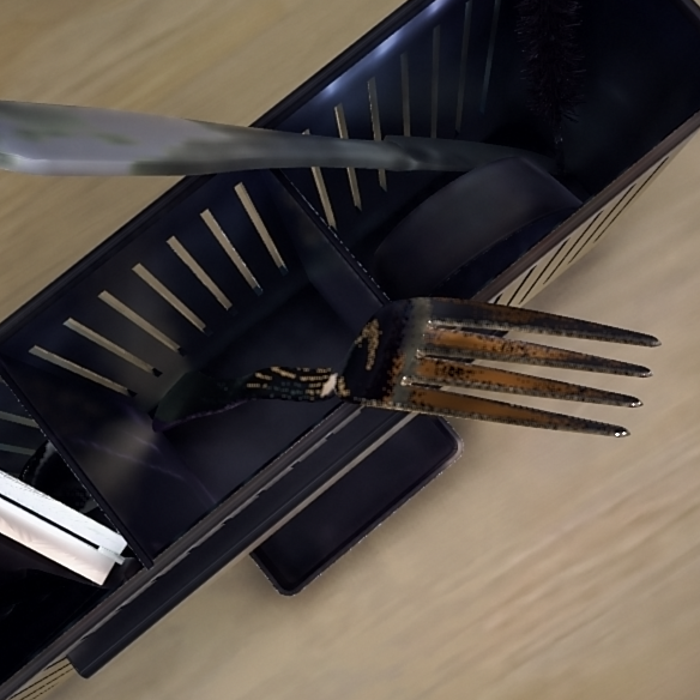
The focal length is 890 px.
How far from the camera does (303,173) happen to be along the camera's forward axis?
0.22 metres

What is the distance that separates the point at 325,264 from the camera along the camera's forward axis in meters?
0.22

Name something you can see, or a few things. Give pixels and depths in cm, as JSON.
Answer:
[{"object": "metal utensil", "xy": [22, 124], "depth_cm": 13.6}, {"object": "dark utensil", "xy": [386, 341], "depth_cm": 17.5}]

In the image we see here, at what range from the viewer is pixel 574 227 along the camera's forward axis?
186mm

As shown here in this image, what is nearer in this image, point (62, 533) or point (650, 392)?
point (62, 533)

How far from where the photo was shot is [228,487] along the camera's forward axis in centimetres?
28.8

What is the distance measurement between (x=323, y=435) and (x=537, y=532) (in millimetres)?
129

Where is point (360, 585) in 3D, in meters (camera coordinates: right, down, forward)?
(0.003, 0.076, 0.284)

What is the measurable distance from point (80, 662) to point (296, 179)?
12.5 cm

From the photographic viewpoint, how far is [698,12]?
0.19m

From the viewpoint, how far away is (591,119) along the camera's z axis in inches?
10.31

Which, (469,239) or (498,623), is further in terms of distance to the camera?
(498,623)

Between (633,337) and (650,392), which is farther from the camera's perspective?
(650,392)

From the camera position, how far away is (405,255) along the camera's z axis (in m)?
0.24

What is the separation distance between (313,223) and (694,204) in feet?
0.55

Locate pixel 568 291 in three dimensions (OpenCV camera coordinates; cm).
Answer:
(7.3, -1.9, 29.6)

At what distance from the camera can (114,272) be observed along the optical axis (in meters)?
0.20

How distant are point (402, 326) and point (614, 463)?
5.59 inches
